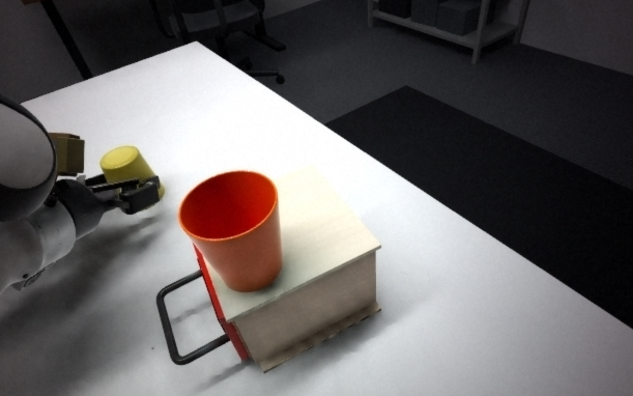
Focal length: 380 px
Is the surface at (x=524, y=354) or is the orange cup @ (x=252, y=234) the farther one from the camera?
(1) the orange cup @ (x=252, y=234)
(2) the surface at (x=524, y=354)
2
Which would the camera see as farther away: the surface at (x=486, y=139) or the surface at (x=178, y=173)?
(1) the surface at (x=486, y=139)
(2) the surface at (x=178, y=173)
1
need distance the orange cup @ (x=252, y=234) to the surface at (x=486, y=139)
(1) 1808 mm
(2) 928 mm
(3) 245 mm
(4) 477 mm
1
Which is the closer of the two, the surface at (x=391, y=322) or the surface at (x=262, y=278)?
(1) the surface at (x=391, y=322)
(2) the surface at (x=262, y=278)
2
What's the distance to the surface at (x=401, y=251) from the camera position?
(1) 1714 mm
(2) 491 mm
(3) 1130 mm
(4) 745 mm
2
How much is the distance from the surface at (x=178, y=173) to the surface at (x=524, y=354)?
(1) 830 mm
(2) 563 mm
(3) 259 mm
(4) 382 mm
2
